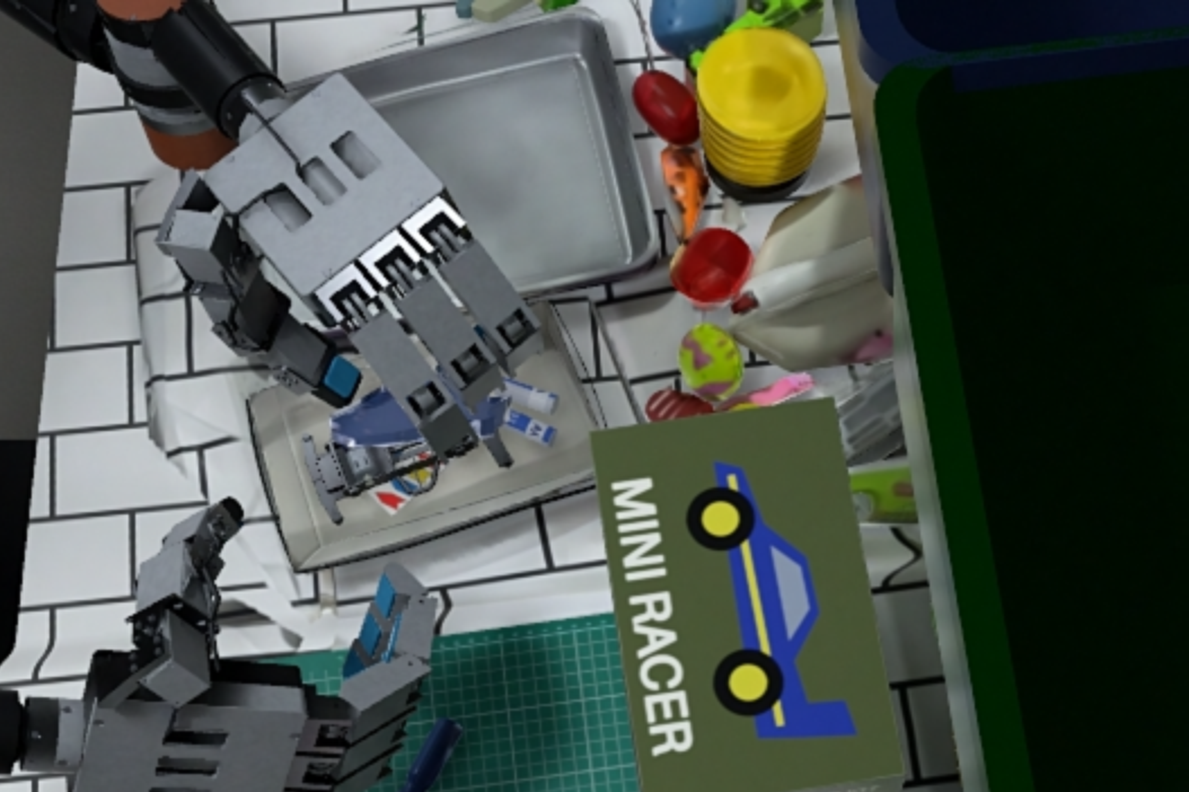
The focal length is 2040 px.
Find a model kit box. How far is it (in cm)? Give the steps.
Pixel: (705, 680)
Endpoints: (618, 631), (870, 592)
Apparent size = √((870 - 618)² + (631 - 592)²) = 255 px
Actual size ≈ 14.3 cm
Depth = focal length · actual size / apparent size = 2040 · 14.3 / 255 = 114.4 cm
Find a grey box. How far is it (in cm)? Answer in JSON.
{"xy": [305, 531], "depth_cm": 143.0}
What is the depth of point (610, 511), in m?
1.16
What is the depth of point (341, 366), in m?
1.24
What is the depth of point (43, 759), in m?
1.09
